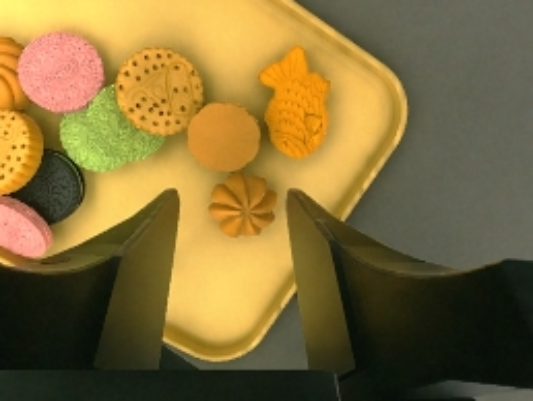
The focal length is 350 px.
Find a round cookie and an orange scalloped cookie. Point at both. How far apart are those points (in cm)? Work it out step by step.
Round cookie: pixel (222, 145), depth: about 20.2 cm
Orange scalloped cookie: pixel (238, 207), depth: about 21.2 cm
Gap in the image plane: about 3.8 cm
Depth gap = 21.2 - 20.2 = 1.0 cm
Total distance = sqrt(gap in the image plane^2 + depth gap^2) = sqrt(3.8^2 + 1.0^2) = 3.9 cm
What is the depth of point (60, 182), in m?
0.207
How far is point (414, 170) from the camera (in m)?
0.233
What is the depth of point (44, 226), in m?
0.204
